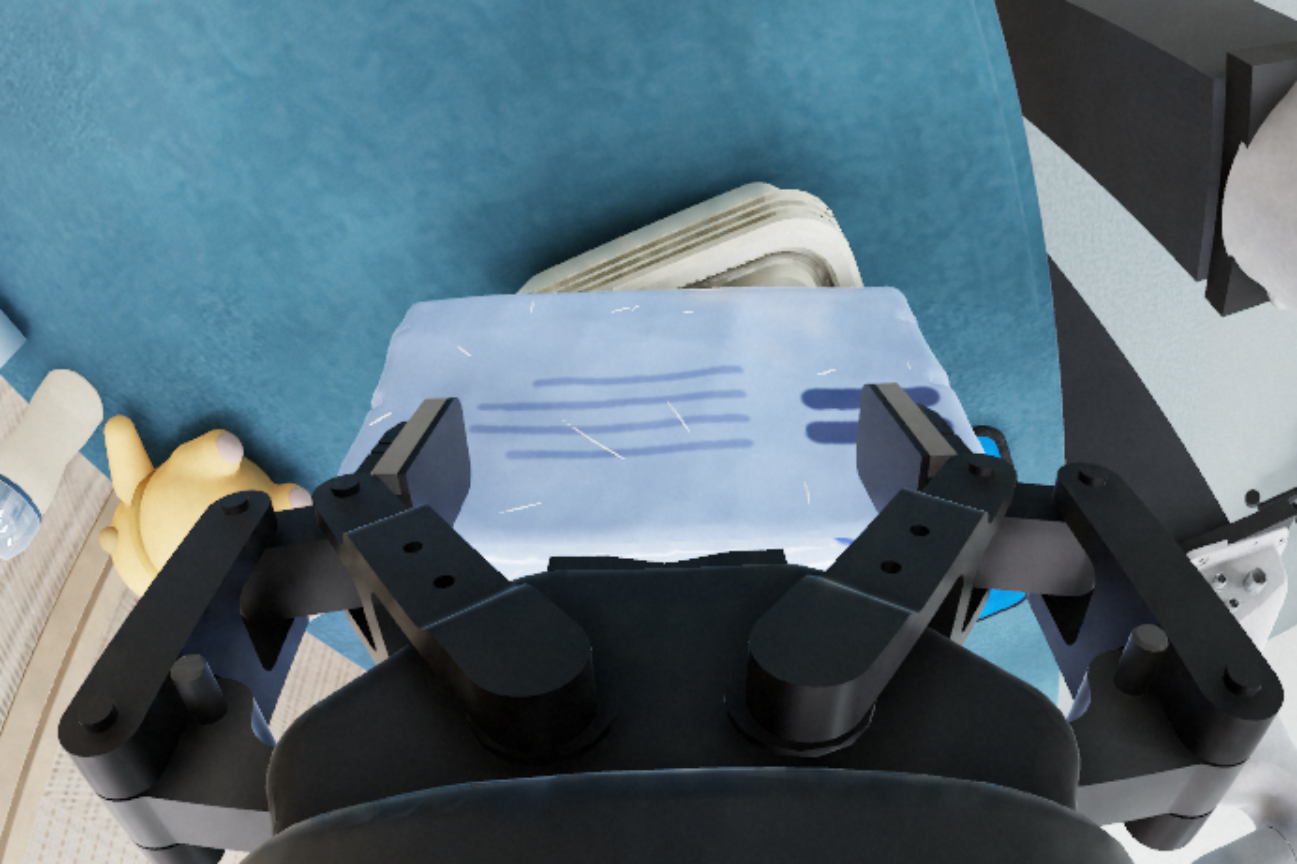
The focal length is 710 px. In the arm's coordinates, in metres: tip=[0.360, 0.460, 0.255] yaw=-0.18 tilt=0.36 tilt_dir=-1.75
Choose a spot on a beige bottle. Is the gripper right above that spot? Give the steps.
Beige bottle: pixel (21, 463)
Going straight down, the gripper lands at: (650, 112)
Gap right in the image ≈ -0.411 m
Gap up in the image ≈ -0.137 m
Image right, in the arm's axes = (cos(yaw), sin(yaw)) = (cos(-0.18), sin(-0.18)) = (0.984, -0.179)
Image up, in the arm's axes = (-sin(yaw), cos(yaw)) = (0.179, 0.984)
Move = gap right * image right + gap up * image up = -0.411 * (0.984, -0.179) + (-0.137) * (0.179, 0.984) = (-0.429, -0.061) m
New position = tip + move = (0.360, 0.460) + (-0.429, -0.061) = (-0.069, 0.399) m
Length of the move = sqrt((-0.429)^2 + (-0.061)^2) = 0.433 m
Lined up (within 0.02 m)? 0.433 >= 0.02, so no
